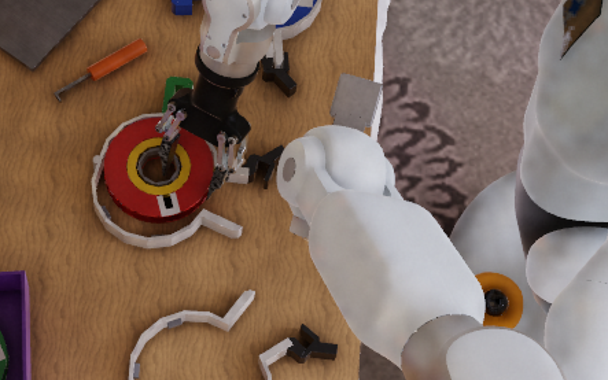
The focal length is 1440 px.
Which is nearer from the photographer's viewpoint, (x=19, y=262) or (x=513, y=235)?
(x=19, y=262)

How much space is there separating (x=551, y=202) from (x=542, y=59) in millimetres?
176

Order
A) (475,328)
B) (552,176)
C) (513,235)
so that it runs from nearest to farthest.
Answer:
(475,328) → (552,176) → (513,235)

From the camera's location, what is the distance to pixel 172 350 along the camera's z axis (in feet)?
5.225

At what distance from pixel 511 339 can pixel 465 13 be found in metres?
1.647

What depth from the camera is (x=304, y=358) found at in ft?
5.191

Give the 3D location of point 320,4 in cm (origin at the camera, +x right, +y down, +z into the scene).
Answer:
(2.0, -22.8, 177.5)

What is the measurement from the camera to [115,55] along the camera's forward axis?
5.644 feet

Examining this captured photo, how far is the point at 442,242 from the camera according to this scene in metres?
1.181

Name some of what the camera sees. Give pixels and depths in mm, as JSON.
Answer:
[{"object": "red reel", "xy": [199, 159], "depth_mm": 1667}, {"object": "white collar", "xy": [266, 357], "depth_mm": 1574}, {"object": "pick", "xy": [107, 61], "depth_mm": 1716}, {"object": "white open ring", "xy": [109, 225], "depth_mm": 1627}]

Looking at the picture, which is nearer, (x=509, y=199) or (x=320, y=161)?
(x=320, y=161)

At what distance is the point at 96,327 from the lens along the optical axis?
159.6 cm

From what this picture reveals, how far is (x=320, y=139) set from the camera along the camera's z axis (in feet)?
4.179

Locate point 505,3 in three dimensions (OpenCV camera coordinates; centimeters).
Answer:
(36.6, -33.9, 261.7)

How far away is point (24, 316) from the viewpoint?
153.8cm

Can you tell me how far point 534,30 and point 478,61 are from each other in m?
0.125

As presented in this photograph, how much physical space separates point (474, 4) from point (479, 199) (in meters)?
0.554

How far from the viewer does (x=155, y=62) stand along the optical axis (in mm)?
1740
